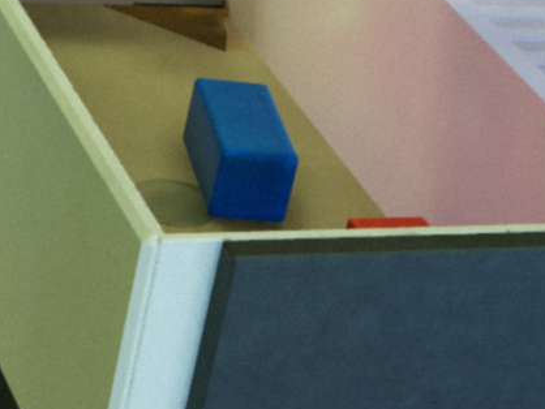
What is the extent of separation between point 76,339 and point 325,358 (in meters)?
0.075

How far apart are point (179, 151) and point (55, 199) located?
183 mm

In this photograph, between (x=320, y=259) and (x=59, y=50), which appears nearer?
(x=320, y=259)

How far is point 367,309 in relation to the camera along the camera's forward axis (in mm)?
589

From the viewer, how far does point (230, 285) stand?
0.566 m

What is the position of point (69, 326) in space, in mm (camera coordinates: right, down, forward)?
(-59, 36, 618)

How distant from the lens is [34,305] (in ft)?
2.124

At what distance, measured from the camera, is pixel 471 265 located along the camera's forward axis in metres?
0.595

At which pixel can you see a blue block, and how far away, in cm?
(252, 181), 76.0 cm

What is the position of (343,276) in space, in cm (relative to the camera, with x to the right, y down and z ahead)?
(2.0, 2.0, 57.9)

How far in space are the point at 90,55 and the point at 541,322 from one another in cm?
30.8

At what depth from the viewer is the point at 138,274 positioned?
0.568 metres

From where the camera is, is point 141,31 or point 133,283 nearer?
point 133,283

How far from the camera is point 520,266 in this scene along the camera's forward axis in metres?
0.602

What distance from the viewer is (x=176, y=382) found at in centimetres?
59.0

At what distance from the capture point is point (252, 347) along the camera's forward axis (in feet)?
1.903

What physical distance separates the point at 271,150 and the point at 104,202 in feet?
0.584

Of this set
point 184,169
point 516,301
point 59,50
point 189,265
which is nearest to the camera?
point 189,265
